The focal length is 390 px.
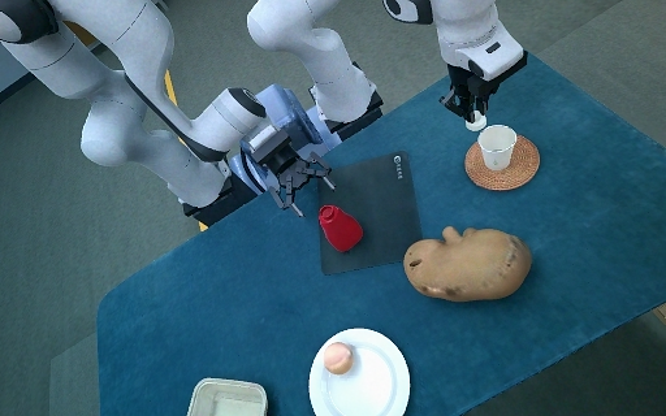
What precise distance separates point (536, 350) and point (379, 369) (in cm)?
28.9

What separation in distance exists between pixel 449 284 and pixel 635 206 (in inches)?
15.46

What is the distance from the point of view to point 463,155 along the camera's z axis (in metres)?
0.927

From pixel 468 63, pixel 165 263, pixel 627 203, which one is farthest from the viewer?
pixel 165 263

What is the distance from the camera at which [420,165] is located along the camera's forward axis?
95.8cm

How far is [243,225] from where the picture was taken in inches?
42.42

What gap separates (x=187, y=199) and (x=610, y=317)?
41.12 inches

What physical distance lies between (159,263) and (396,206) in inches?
27.78

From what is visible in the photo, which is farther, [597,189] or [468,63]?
[597,189]

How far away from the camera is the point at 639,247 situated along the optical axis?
70.7cm

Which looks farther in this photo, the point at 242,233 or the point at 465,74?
the point at 242,233

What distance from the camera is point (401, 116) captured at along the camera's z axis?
105.3 centimetres

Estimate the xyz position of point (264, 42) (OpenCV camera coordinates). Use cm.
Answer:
(-14.7, -35.8, 83.8)

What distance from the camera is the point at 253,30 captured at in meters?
0.831

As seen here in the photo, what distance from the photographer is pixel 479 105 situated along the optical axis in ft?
2.472

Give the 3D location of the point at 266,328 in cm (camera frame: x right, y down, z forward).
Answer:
(-15.6, 28.1, 90.6)

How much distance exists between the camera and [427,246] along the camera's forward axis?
752mm
